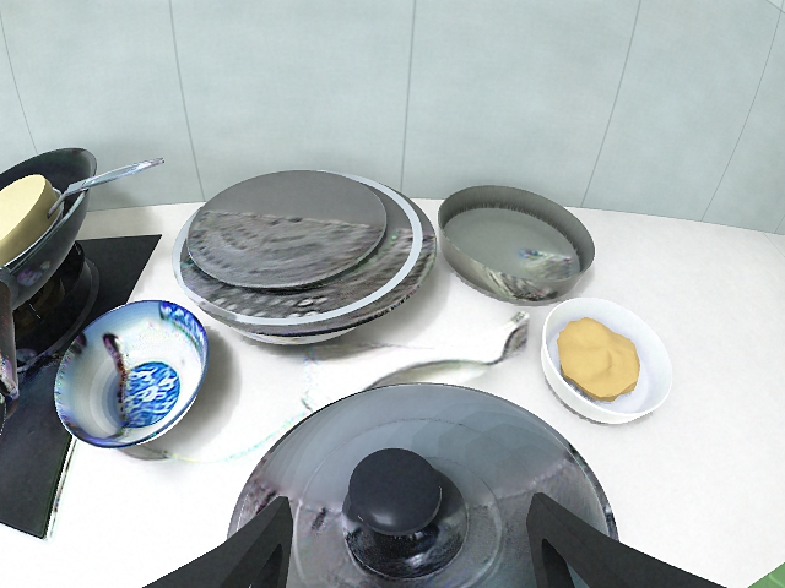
<question>I'm the arm. In my wrist camera, how far is the plate at (247, 240) above or below where I'm pointing? Answer in a sentence.</question>
<answer>Go 3.7 cm up.</answer>
<question>Left or right: where is the plate at (247, 240) relative to the jaws? Tell me briefly.</question>
<answer>Confirmed: left.</answer>
<question>Would the gripper have to move left or right to meet the yellowish food at (590, 344)? Answer in a sentence.</question>
<answer>The answer is right.</answer>
